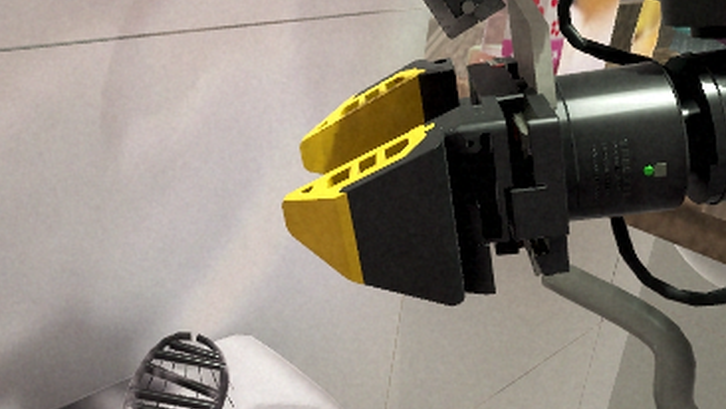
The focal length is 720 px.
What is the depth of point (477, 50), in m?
0.563
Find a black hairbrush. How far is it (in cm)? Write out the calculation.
Location: (219, 360)
Edge pixels: (128, 386), (230, 386)
Size in pixels = 230 - 128 = 102 px
Physical size ≈ 5.9 cm
Depth = focal length · physical size / size in pixels = 720 · 5.9 / 102 = 41.6 cm
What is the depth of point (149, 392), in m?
0.417
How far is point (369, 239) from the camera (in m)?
0.243
